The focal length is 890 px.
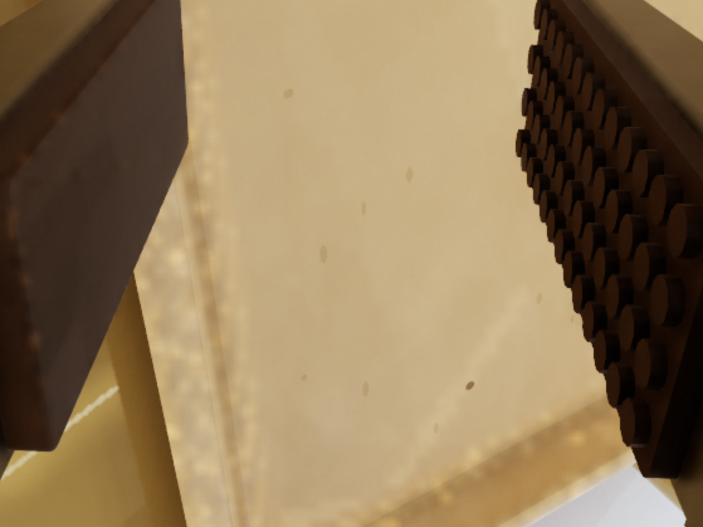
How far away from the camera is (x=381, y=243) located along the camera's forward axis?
204 millimetres

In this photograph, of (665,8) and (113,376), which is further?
(665,8)

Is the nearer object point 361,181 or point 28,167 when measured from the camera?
point 28,167

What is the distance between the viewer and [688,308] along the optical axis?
0.052 meters

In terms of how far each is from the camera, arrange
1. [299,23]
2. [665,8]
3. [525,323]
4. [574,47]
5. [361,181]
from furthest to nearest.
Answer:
[525,323] > [665,8] > [361,181] > [299,23] > [574,47]

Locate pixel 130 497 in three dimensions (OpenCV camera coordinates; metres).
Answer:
(-0.050, 0.053, 0.199)

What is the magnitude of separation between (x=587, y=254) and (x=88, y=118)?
0.039 metres

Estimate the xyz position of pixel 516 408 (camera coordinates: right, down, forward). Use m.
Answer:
(0.049, 0.043, 0.265)

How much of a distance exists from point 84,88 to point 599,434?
249 mm

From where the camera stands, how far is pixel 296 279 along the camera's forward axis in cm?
19.4

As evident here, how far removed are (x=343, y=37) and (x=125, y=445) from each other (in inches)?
3.86

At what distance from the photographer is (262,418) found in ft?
0.681

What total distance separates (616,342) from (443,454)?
0.645 feet

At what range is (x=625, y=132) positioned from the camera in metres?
0.062

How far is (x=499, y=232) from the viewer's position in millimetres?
225

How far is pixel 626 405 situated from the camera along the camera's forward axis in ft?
0.194

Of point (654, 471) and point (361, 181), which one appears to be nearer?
point (654, 471)

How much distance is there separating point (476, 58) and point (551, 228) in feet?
0.393

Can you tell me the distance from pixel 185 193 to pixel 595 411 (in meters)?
0.174

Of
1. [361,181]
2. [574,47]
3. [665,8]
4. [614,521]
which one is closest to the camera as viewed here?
[574,47]

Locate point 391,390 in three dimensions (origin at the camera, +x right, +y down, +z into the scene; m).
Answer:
(0.010, 0.033, 0.229)

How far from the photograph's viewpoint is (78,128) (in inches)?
2.38

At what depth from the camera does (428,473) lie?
10.03 inches
